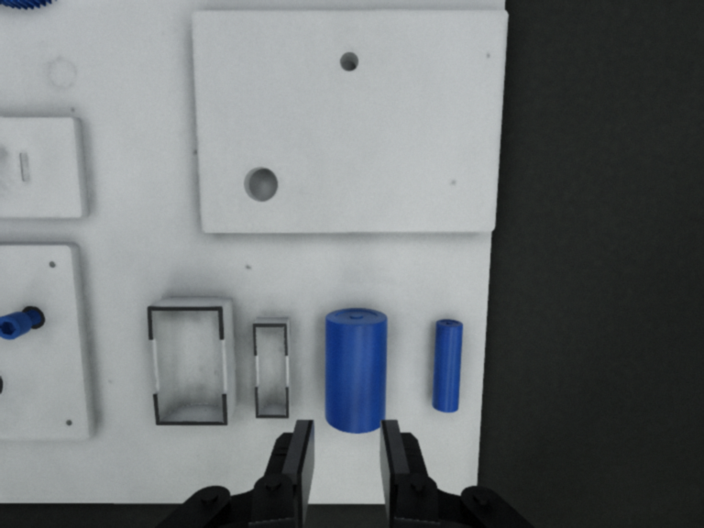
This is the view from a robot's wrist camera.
In camera coordinates, the spot at (302, 181) has a depth of 22 cm.
From the lens, the thin blue rod near (453, 333) is about 23 cm away.
Going straight from the spot at (372, 509) to the spot at (302, 181) covers 21 cm.
From where the picture was taken, the large blue cylinder near (361, 351) is about 22 cm away.
Seen from the camera, the spot at (148, 59) lies at a depth of 23 cm.
The spot at (29, 35) and the large blue cylinder near (361, 351) are 23 cm apart.
The spot at (508, 103) sits 24 cm from the camera.
Taking depth into account, the spot at (148, 59) and the thin blue rod near (453, 333) are 21 cm apart.
